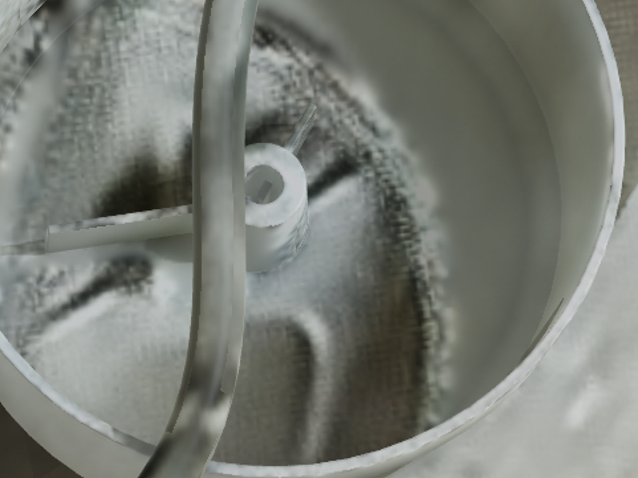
Measured from the camera, the bent metal rod at (223, 80) is 96.6cm away.
Taking depth into account, pixel (373, 29) and the bent metal rod at (223, 80) are 10.2cm apart.
From pixel (380, 197) to pixel (173, 47) it is 6.6cm.
Relative to the camera, pixel (373, 29) sits at a depth of 106.0cm.
Pixel (391, 188) lies at roughly 104.8cm from the camera.
